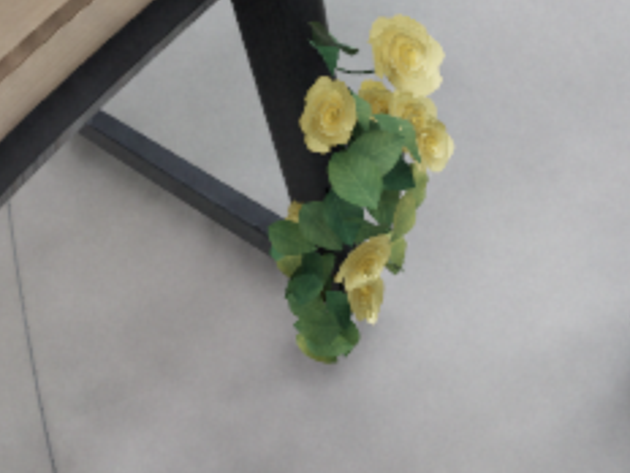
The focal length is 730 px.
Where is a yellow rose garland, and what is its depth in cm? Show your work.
Pixel: (414, 47)
Edge pixels: (372, 46), (442, 62)
Apparent span = sqrt((442 - 372)^2 + (62 - 46)^2) = 72 px
Physical span ≈ 3.0 cm
Depth = focal length * physical span / apparent span = 730 * 3.0 / 72 = 30.4 cm
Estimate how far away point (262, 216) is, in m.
0.582
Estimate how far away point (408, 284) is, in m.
0.579
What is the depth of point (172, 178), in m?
0.620
